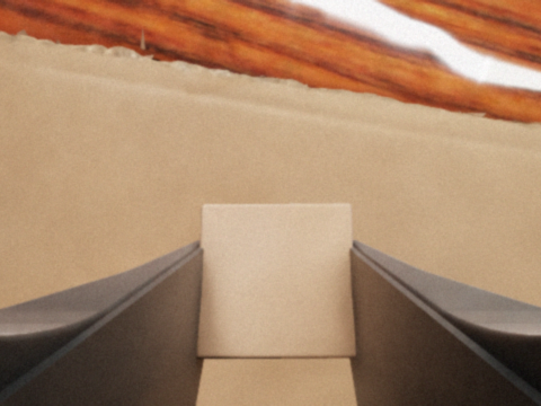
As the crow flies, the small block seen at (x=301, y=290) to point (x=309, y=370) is 0.114 metres.
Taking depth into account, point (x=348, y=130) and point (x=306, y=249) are 0.137 metres apart.
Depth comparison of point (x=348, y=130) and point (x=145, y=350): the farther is point (x=348, y=130).
